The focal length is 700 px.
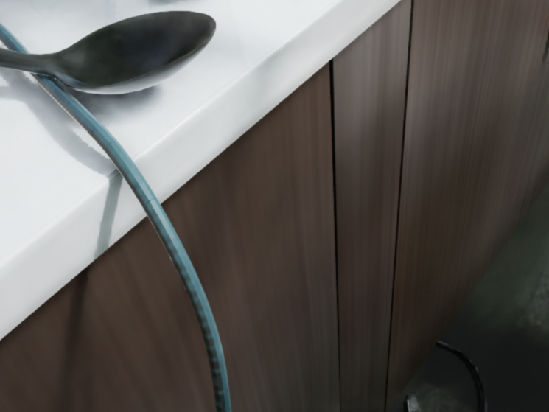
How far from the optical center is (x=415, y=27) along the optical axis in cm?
61.9

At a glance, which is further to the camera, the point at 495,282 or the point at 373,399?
the point at 495,282

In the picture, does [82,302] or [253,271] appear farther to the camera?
[253,271]

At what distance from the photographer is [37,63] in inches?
16.31

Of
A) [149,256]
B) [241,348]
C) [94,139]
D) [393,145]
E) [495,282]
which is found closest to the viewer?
[94,139]

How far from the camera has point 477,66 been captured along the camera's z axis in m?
0.79

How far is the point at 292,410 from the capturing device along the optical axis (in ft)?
2.45

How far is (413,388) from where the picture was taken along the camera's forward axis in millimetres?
1212

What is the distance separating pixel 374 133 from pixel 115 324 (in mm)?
312

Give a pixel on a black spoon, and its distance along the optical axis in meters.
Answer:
[155,39], 0.422 meters

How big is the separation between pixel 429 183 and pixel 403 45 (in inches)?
9.61

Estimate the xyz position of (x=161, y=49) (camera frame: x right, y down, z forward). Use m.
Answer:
(-0.068, -0.094, 0.421)

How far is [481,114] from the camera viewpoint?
87.6 cm

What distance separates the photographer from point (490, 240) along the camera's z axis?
1.21 metres

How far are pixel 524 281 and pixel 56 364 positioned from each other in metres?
1.13

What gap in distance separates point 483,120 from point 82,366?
63.7 centimetres

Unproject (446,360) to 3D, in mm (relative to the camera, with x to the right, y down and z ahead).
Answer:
(306, 274, 1246)

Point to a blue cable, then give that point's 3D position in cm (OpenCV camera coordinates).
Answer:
[215,347], at (-3.2, 7.7, 38.2)

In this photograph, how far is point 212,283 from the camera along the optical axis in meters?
0.51
